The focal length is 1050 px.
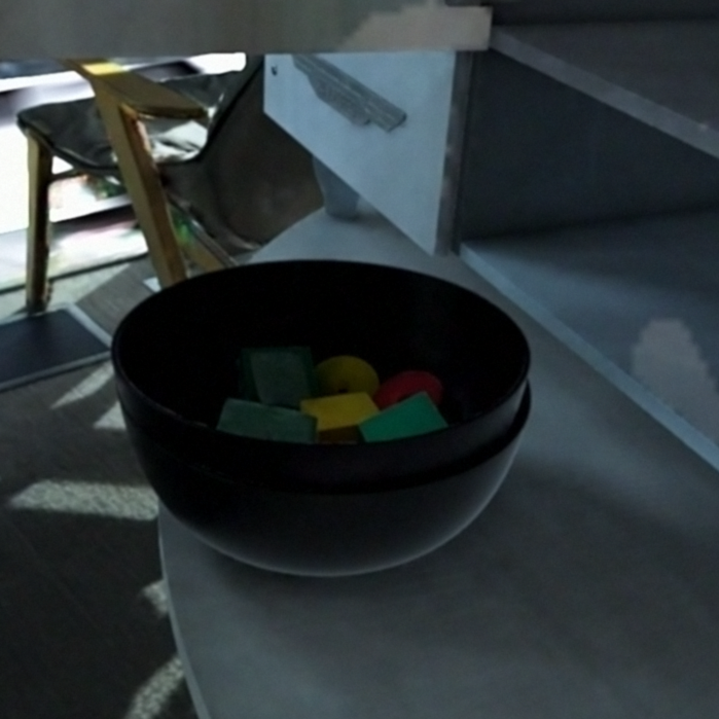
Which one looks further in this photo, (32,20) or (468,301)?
(468,301)

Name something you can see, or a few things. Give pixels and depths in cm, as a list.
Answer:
- black bowl (246, 527): 38.0 cm

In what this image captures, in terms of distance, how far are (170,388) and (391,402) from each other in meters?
0.10

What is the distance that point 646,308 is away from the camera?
484 millimetres

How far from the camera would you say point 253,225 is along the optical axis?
5.578ft

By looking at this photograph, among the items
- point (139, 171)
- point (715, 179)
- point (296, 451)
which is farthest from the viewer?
point (139, 171)

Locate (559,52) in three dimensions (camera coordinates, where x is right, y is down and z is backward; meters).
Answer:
(0.086, -0.133, -0.446)

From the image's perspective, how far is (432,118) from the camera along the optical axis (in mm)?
519

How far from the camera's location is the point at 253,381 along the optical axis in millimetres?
470

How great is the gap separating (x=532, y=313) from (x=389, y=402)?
0.260ft

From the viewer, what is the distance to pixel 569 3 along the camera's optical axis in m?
0.49

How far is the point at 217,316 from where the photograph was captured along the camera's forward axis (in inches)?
19.25

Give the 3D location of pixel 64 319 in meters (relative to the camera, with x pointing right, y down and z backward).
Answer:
(-0.577, -0.079, -2.079)

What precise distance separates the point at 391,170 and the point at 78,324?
62.91 inches

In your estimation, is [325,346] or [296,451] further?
[325,346]

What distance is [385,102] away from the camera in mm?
560

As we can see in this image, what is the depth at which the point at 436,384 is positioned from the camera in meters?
0.47

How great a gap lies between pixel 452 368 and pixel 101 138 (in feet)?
4.73
